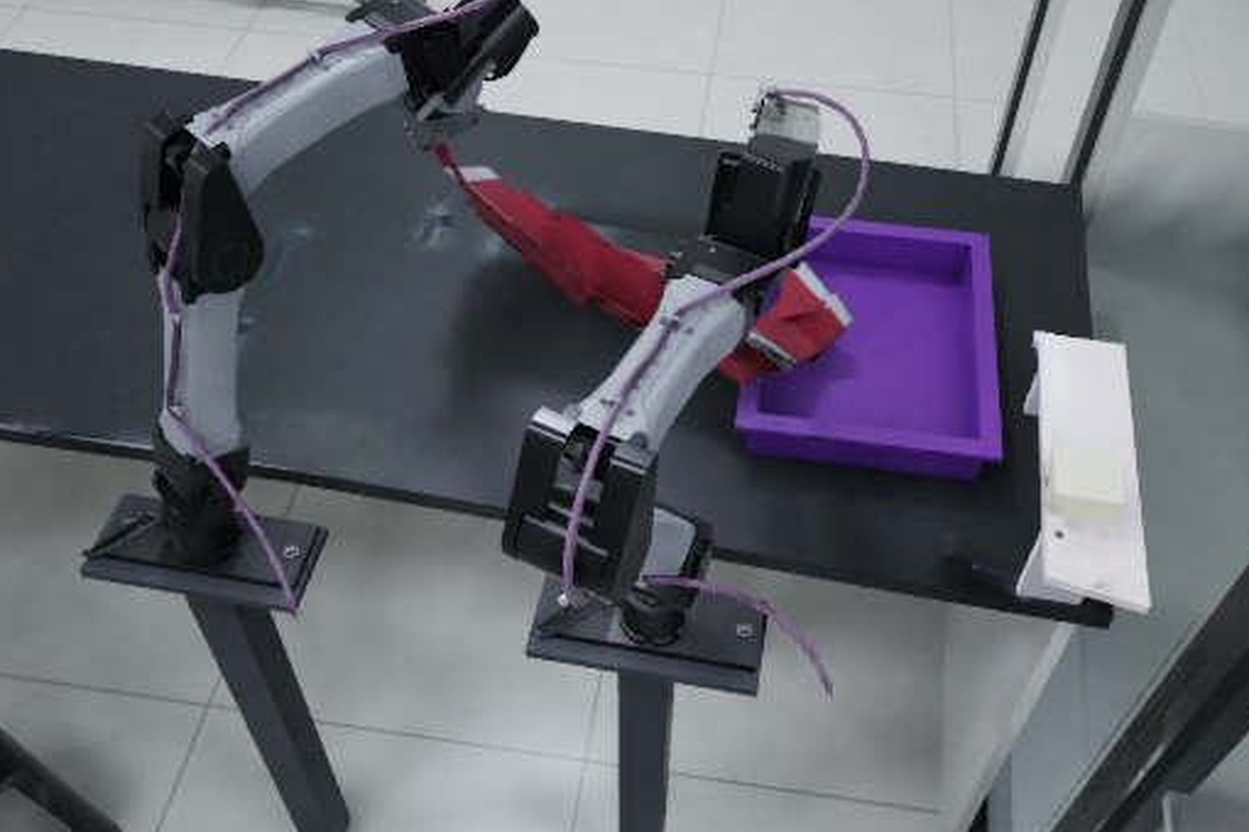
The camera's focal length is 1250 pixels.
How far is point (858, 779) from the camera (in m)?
1.90
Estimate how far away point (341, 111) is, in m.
1.06
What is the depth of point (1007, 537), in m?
1.32
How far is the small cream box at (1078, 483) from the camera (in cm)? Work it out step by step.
Real size ≈ 7.2 cm
Opposite edges: (1046, 479), (1126, 490)
Size in the image = √((1126 − 1046)² + (490 − 479)²) = 81 px
Distance = focal length × real size / size in the image = 1250 × 7.2 / 81 = 111.1 cm
